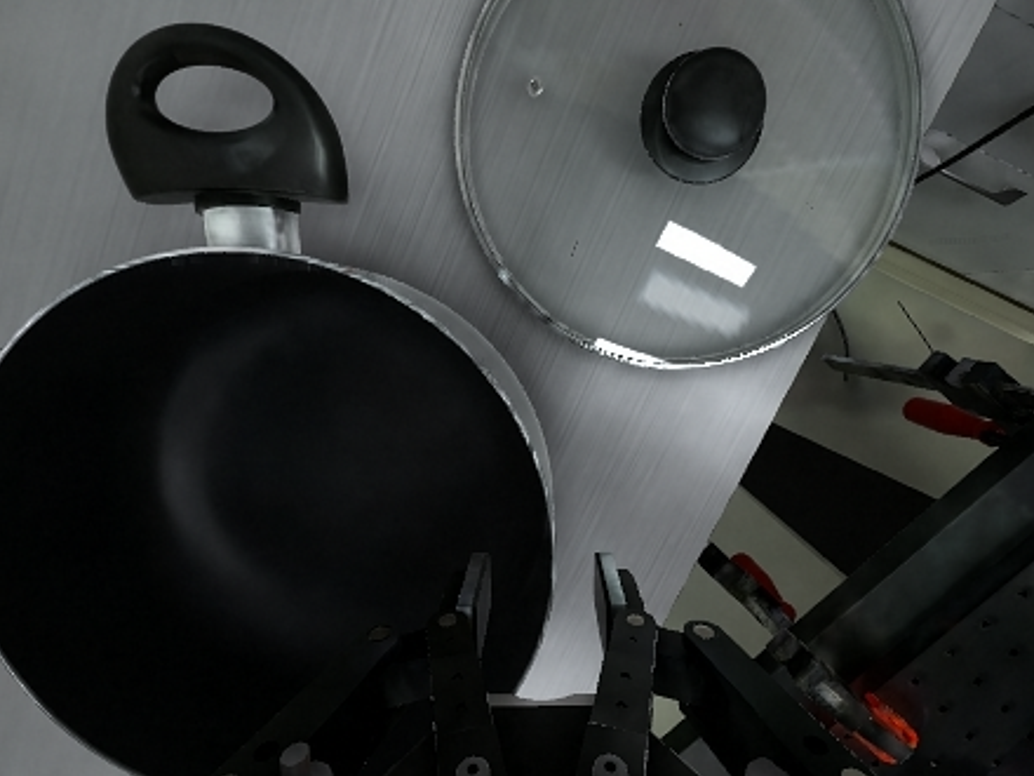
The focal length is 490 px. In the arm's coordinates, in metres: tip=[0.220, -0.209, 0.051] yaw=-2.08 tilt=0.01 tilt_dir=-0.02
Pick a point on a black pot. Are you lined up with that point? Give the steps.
Black pot: at (217, 473)
Going straight down, the gripper lands at: (542, 490)
Offset right in the picture ≈ -0.198 m
Offset up in the picture ≈ 0.003 m
Picture right, in the arm's axes = (cos(yaw), sin(yaw)) = (cos(-2.08), sin(-2.08)) = (-0.487, -0.873)
Picture up, in the arm's axes = (-sin(yaw), cos(yaw)) = (0.873, -0.487)
Move = offset right × picture right + offset up × picture up = -0.198 × (-0.487, -0.873) + 0.003 × (0.873, -0.487) = (0.099, 0.171) m
Goal = tip + move = (0.220, -0.209) + (0.099, 0.171) = (0.319, -0.038) m
Distance to move = √(0.099² + 0.171²) = 0.198 m
Lined up (within 0.02 m)? 0.198 ≥ 0.02, so no
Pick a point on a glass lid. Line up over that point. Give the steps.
Glass lid: at (638, 233)
Going straight down, the gripper lands at: (542, 490)
Offset right in the picture ≈ 0.049 m
Offset up in the picture ≈ 0.138 m
Picture right, in the arm's axes = (cos(yaw), sin(yaw)) = (cos(-2.08), sin(-2.08)) = (-0.487, -0.873)
Picture up, in the arm's axes = (-sin(yaw), cos(yaw)) = (0.873, -0.487)
Move = offset right × picture right + offset up × picture up = 0.049 × (-0.487, -0.873) + 0.138 × (0.873, -0.487) = (0.097, -0.110) m
Goal = tip + move = (0.220, -0.209) + (0.097, -0.110) = (0.317, -0.319) m
Distance to move = √(0.097² + (-0.110)²) = 0.147 m
Lined up before moving (within 0.02 m)? 0.147 ≥ 0.02, so no
